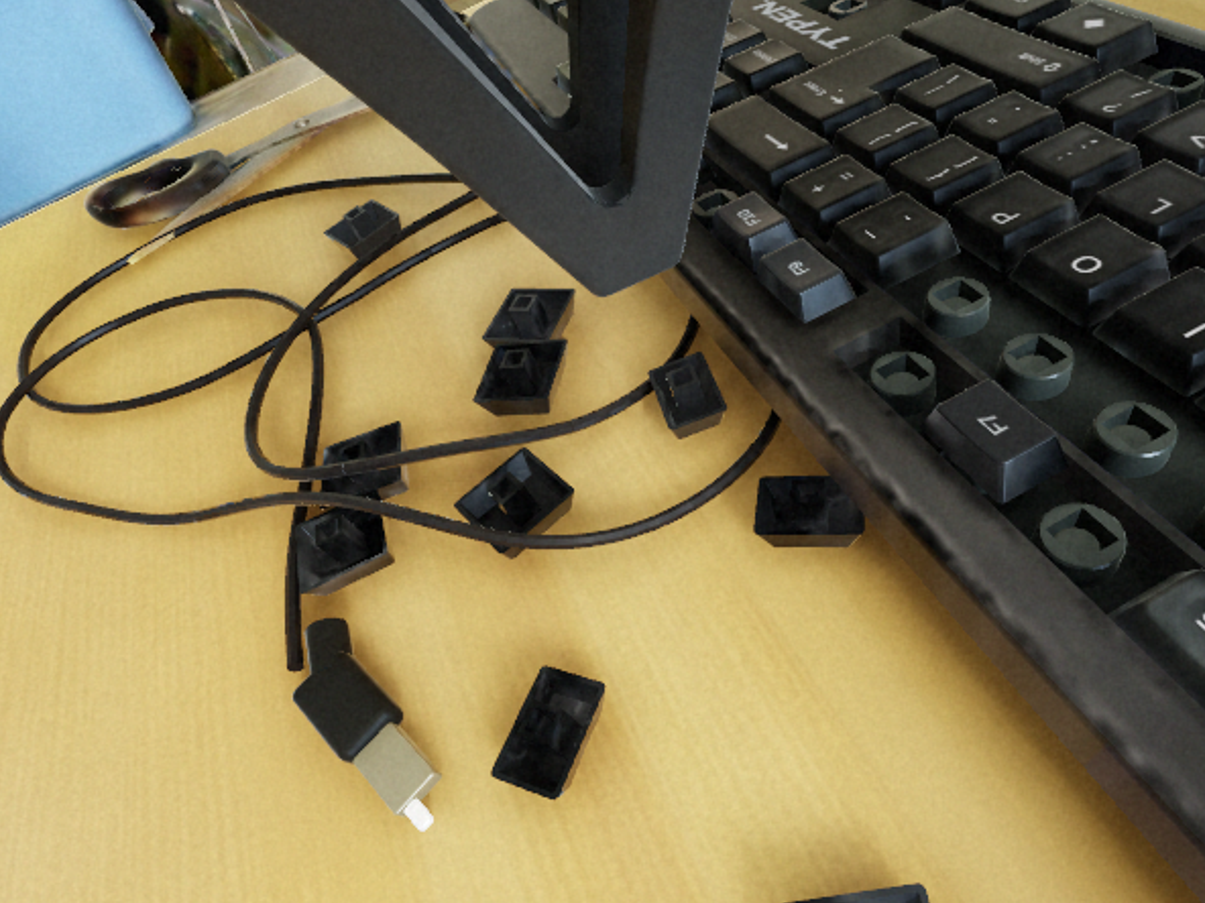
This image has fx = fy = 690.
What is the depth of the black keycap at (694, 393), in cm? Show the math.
Real size ≈ 1.2 cm
Opposite edges: (660, 406), (716, 385)
Apparent size = sqrt((716 - 660)^2 + (406 - 385)^2) = 60 px
Distance from the camera = focal length * real size / apparent size = 690 * 1.2 / 60 = 13.8 cm
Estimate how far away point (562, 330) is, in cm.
16.3
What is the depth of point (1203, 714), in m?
0.074
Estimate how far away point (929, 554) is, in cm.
9.3
